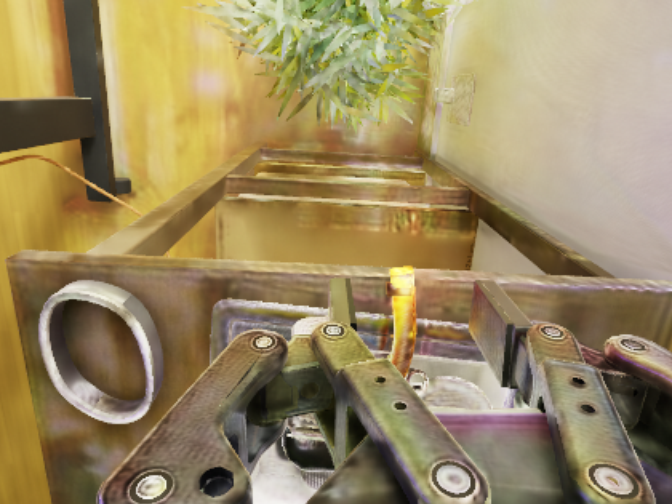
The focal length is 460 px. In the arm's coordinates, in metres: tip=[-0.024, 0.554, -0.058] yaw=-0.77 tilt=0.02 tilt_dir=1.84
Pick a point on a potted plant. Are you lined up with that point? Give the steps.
Potted plant: pixel (357, 42)
Where the gripper would land: (401, 282)
Gap right in the image ≈ -0.003 m
Gap up in the image ≈ 0.127 m
Image right, in the arm's axes = (cos(yaw), sin(yaw)) = (cos(-0.77), sin(-0.77)) = (0.718, -0.696)
Image up, in the arm's axes = (-sin(yaw), cos(yaw)) = (0.696, 0.718)
Move = gap right · image right + gap up · image up = -0.003 · (0.718, -0.696) + 0.127 · (0.696, 0.718) = (0.086, 0.093) m
New position = tip + move = (-0.024, 0.554) + (0.086, 0.093) = (0.062, 0.647) m
Length of the move = √(0.086² + 0.093²) = 0.127 m
Lined up (within 0.02 m)? 0.127 ≥ 0.02, so no
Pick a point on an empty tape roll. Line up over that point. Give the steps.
Empty tape roll: pixel (136, 319)
Where the gripper would land: (401, 282)
Gap right in the image ≈ -0.124 m
Gap up in the image ≈ -0.033 m
Image right, in the arm's axes = (cos(yaw), sin(yaw)) = (cos(-0.77), sin(-0.77)) = (0.718, -0.696)
Image up, in the arm's axes = (-sin(yaw), cos(yaw)) = (0.696, 0.718)
Move = gap right · image right + gap up · image up = -0.124 · (0.718, -0.696) + (-0.033) · (0.696, 0.718) = (-0.112, 0.063) m
New position = tip + move = (-0.024, 0.554) + (-0.112, 0.063) = (-0.136, 0.617) m
Length of the move = √((-0.112)² + 0.063²) = 0.129 m
Lined up already (within 0.02 m)? 0.129 ≥ 0.02, so no
